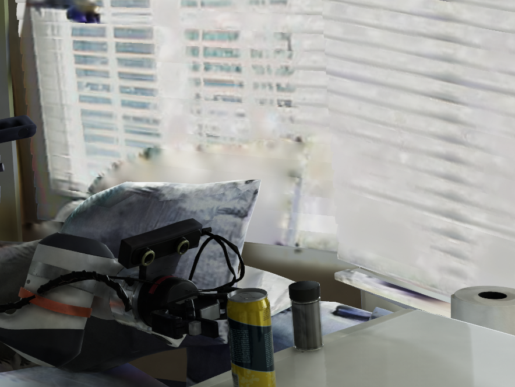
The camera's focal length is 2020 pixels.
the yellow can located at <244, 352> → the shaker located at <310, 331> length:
0.2m
